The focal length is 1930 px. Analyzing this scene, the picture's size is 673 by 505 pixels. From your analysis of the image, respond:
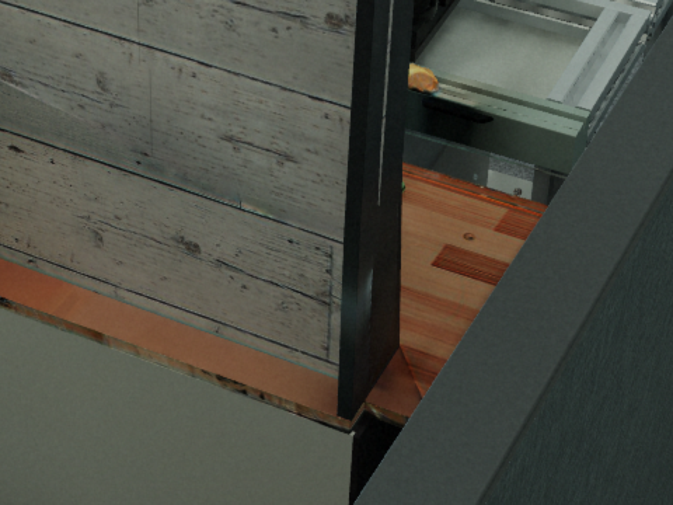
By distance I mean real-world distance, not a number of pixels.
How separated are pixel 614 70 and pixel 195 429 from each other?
523 millimetres

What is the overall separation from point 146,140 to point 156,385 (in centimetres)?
18.4

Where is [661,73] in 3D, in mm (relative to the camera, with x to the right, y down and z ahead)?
(208, -115, 1245)

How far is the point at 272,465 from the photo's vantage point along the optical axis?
4.408 ft

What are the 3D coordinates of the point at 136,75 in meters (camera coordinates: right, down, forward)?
(-0.128, -0.114, 1.240)

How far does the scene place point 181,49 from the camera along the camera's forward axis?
1.21m

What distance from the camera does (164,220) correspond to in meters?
1.30

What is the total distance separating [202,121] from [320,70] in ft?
0.34

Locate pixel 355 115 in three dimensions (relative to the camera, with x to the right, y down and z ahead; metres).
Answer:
(0.011, -0.080, 1.135)

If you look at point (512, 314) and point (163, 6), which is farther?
point (163, 6)

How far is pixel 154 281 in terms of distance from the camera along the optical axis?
4.401 feet

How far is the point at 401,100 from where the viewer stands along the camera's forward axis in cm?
120.6

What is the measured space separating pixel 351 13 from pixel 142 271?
11.57 inches

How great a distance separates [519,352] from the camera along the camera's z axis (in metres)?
1.03

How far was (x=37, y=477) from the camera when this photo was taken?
4.829 ft

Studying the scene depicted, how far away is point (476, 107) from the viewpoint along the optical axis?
159.5 centimetres

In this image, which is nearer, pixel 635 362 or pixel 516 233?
pixel 635 362

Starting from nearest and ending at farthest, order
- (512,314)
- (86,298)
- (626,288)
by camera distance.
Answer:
(512,314), (626,288), (86,298)

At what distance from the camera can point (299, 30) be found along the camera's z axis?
1.16 meters

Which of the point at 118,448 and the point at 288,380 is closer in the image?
the point at 288,380

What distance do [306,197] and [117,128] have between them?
0.14 metres

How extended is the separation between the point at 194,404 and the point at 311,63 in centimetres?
29.2

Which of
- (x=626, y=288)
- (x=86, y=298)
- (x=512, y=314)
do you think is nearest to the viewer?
(x=512, y=314)
